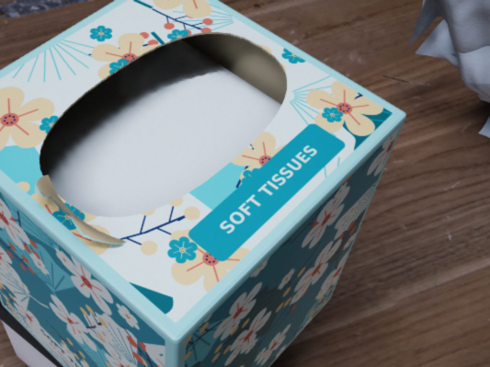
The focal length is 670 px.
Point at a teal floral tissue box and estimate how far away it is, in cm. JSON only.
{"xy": [125, 164], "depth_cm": 23.6}
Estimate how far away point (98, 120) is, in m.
0.25
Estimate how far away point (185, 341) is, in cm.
17.5
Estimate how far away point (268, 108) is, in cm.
25.4
